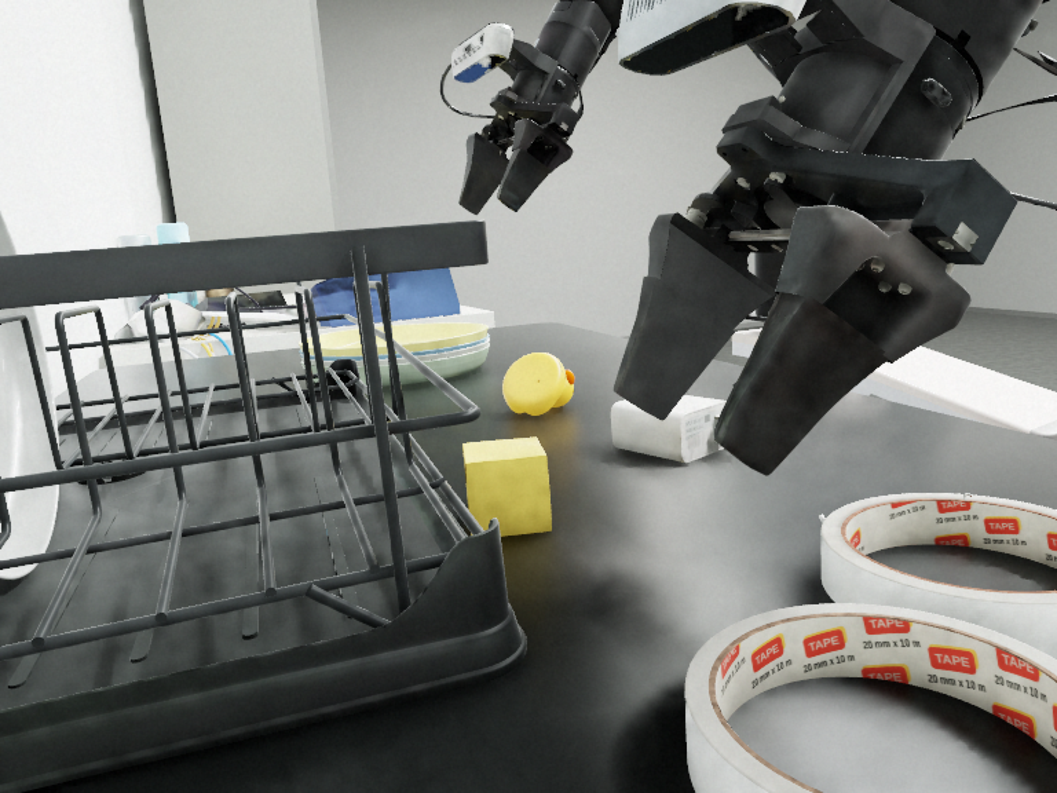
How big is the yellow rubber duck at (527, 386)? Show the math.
True size ≈ 4.9 cm
Edge pixels: (503, 397), (567, 370)
Size in pixels = √((567 - 503)² + (397 - 370)²) = 69 px
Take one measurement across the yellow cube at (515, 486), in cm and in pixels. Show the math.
True size ≈ 3.5 cm
Edge pixels: (466, 491), (549, 483)
Size in pixels = √((549 - 466)² + (491 - 483)²) = 83 px
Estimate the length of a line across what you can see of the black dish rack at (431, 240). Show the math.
True size ≈ 9.8 cm
Edge pixels: (227, 239), (255, 606)
Size in pixels = √((255 - 227)² + (606 - 239)²) = 368 px
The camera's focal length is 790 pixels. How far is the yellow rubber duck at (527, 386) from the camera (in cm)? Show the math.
Distance from the camera = focal length × true size / size in pixels = 790 × 4.9 / 69 = 56.1 cm
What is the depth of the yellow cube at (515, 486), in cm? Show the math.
Distance from the camera = focal length × true size / size in pixels = 790 × 3.5 / 83 = 33.3 cm
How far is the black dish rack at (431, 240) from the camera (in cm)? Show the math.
Distance from the camera = focal length × true size / size in pixels = 790 × 9.8 / 368 = 21.0 cm
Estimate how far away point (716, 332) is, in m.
0.312
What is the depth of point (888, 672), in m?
0.213
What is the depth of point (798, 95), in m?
0.255
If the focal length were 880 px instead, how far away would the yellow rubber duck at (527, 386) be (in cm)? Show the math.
Distance from the camera = focal length × true size / size in pixels = 880 × 4.9 / 69 = 62.5 cm
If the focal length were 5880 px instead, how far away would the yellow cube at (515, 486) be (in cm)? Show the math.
Distance from the camera = focal length × true size / size in pixels = 5880 × 3.5 / 83 = 248.0 cm
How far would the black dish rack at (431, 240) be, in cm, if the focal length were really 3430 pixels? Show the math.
Distance from the camera = focal length × true size / size in pixels = 3430 × 9.8 / 368 = 91.3 cm
